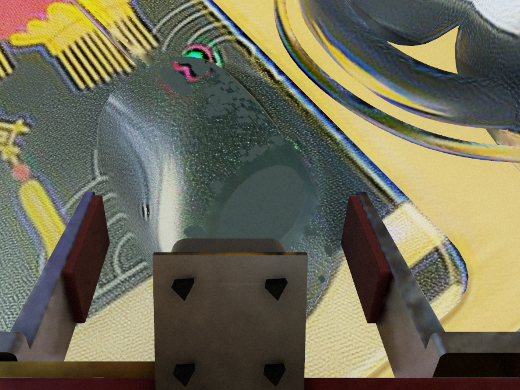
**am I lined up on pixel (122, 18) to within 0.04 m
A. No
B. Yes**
A

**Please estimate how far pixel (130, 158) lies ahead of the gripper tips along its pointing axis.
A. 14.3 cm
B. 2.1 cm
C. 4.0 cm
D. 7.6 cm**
B

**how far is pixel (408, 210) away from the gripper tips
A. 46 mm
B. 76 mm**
B

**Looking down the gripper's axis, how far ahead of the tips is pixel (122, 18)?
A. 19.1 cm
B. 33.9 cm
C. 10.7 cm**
C

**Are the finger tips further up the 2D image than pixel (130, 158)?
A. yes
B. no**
B

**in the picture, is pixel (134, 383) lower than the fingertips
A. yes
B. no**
A

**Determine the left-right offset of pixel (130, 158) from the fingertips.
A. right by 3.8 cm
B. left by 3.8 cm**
B

